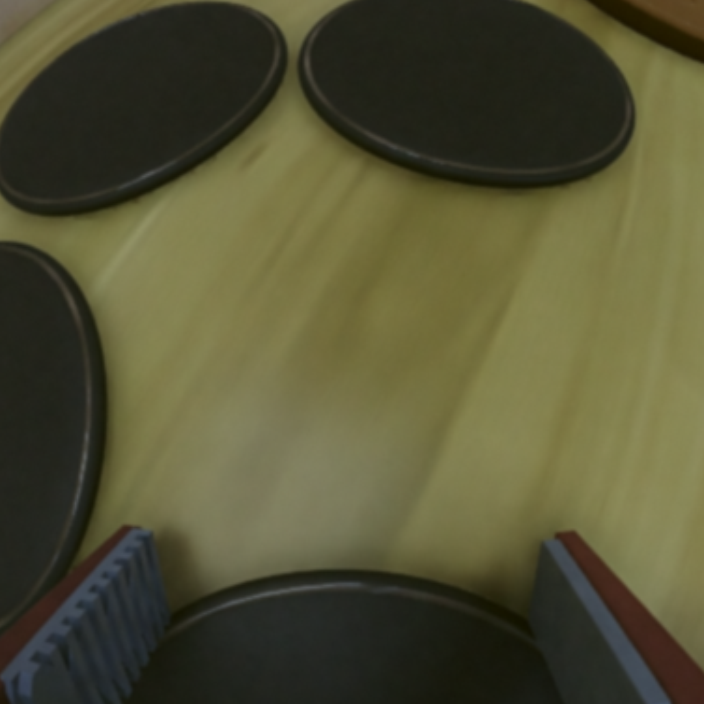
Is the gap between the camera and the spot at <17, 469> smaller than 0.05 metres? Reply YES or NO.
NO

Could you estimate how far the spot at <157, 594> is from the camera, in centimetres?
around 7.4 centimetres

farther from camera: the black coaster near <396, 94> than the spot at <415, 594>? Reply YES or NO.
YES

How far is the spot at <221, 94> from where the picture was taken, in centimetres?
around 12.4 centimetres

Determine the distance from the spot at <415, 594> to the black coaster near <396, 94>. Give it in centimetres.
around 12.3 centimetres

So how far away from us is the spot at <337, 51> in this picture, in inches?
around 5.1 inches

